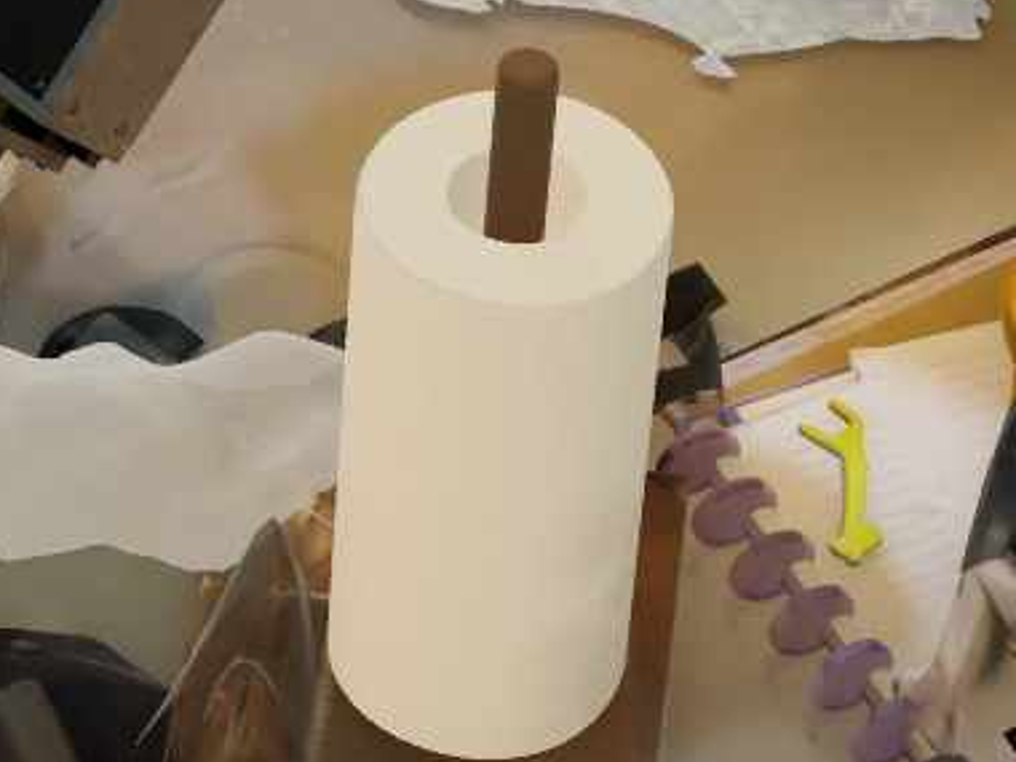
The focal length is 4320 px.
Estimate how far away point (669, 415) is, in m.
1.49
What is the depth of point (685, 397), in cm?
148.8
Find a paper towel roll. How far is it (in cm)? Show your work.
Position in the image: (458, 407)
Opposite edges: (342, 414), (649, 437)
Apparent size = sqrt((649 - 342)**2 + (437 - 414)**2) = 308 px
Real size ~ 9.2 cm
Depth = focal length * real size / apparent size = 4320 * 9.2 / 308 = 129.0 cm
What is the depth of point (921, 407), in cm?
147.1
